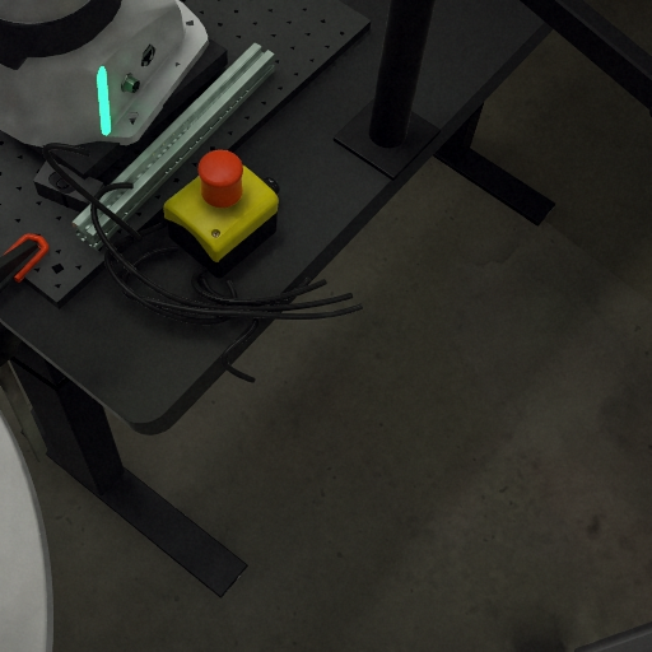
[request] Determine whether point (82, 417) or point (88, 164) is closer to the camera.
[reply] point (88, 164)
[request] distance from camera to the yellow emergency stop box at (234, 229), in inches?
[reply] about 32.9 inches
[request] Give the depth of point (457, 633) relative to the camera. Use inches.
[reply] about 60.4 inches
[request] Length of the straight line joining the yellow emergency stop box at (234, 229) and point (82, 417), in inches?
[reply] about 23.5 inches
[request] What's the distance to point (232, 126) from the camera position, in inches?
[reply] about 36.9 inches
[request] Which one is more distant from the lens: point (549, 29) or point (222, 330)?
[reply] point (549, 29)
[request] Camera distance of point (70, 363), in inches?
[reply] about 32.4 inches
